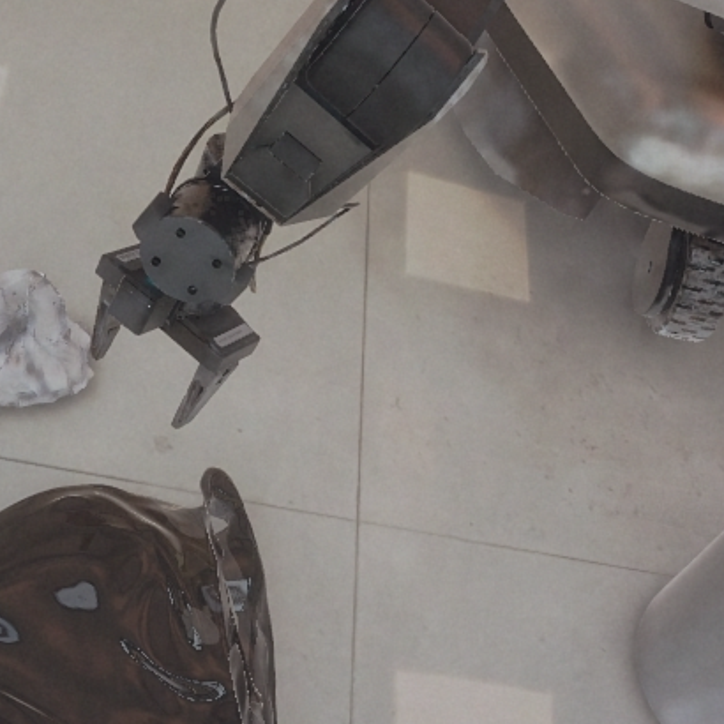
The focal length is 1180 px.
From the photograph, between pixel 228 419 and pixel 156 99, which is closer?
pixel 228 419

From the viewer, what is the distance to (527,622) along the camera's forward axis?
3.265 ft

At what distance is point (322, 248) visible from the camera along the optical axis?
1.16m

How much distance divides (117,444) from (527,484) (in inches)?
14.53

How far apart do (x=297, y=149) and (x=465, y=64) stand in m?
0.09

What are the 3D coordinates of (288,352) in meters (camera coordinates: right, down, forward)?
(-0.066, -0.009, 1.076)

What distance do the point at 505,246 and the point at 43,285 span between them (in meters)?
0.52

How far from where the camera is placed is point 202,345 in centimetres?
80.0

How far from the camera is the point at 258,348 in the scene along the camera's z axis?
1.07 m

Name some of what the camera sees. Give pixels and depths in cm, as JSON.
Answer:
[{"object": "black plastic bag", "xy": [140, 694], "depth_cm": 81.2}, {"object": "white crumpled trash", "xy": [34, 366], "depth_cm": 94.6}]

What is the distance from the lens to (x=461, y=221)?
1242mm

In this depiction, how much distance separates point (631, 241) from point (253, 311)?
1.521 ft

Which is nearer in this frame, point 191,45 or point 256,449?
point 256,449

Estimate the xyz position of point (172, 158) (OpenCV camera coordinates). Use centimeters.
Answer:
(-18.4, -19.8, 116.3)

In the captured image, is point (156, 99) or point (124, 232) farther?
point (156, 99)

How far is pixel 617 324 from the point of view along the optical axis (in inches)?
48.43

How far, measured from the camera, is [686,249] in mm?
1151

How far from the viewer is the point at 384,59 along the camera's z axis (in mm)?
527
